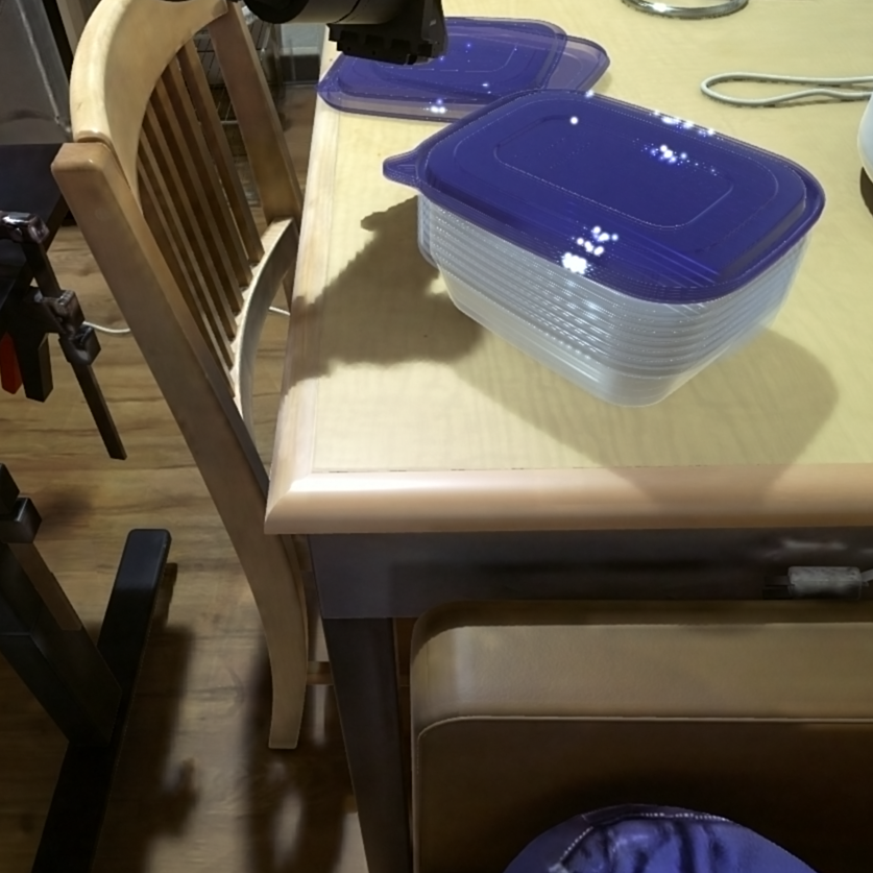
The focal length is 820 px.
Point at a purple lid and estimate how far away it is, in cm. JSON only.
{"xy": [670, 169], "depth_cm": 45.1}
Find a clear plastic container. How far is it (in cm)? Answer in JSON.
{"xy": [591, 366], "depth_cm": 45.5}
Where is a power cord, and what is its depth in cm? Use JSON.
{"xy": [826, 577], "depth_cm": 47.4}
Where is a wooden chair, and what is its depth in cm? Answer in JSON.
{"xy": [150, 148], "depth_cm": 68.1}
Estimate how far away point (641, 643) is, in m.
0.461
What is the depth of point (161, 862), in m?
1.056
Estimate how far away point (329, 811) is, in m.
1.088
